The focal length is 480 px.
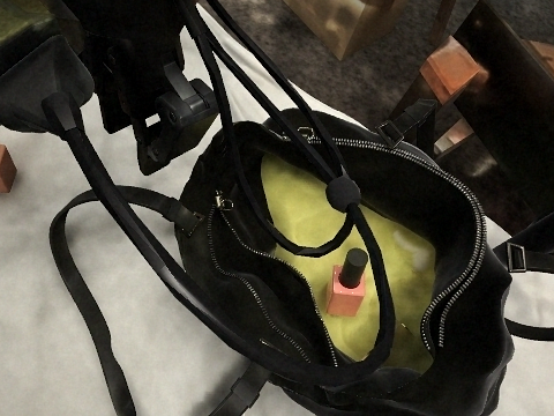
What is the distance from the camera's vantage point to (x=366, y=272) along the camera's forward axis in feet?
1.479

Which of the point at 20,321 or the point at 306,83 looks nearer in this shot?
the point at 20,321

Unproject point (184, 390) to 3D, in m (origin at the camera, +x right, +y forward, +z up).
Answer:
(-0.077, 0.396, -0.151)

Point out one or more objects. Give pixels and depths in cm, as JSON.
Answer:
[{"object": "black bag", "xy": [431, 209], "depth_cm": 39.1}, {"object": "salmon nail polish bottle", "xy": [349, 299], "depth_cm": 40.1}]

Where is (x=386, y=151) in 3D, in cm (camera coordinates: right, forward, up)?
(8.8, 38.9, 4.5)

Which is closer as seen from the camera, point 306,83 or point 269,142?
point 269,142

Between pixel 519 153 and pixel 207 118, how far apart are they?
3.883 ft

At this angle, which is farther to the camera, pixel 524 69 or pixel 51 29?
pixel 524 69

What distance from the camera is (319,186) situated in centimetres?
46.0

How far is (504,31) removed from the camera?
1168mm

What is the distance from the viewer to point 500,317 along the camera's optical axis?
13.11 inches

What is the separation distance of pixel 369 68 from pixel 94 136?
147.9 centimetres

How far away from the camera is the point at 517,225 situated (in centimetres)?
161.2

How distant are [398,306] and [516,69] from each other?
0.968 metres

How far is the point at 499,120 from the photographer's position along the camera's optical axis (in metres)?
1.259

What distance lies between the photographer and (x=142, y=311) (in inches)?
16.39

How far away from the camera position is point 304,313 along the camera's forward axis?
390 millimetres

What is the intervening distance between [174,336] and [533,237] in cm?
32.4
